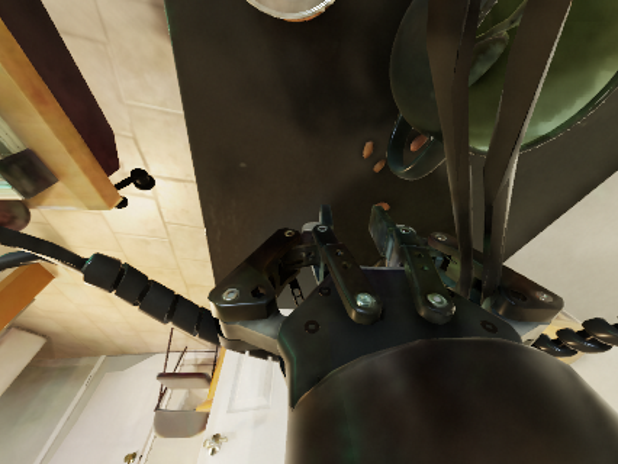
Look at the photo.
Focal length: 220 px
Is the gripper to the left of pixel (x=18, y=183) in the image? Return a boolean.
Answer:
false
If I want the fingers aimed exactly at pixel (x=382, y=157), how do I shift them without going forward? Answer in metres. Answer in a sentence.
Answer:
It needs 0.051 meters right and 0.024 meters up.
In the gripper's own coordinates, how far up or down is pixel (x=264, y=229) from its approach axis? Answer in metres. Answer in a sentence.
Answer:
Move the gripper 0.079 meters down.
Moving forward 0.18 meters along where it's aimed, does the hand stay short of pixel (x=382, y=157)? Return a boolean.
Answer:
false
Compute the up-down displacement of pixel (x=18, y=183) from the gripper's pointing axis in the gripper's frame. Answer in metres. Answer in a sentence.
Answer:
You need 0.005 meters up.
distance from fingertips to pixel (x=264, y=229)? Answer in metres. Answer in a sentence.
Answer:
The gap is 0.173 meters.
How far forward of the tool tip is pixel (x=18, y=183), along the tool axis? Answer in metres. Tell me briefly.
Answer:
About 0.078 meters, forward only.
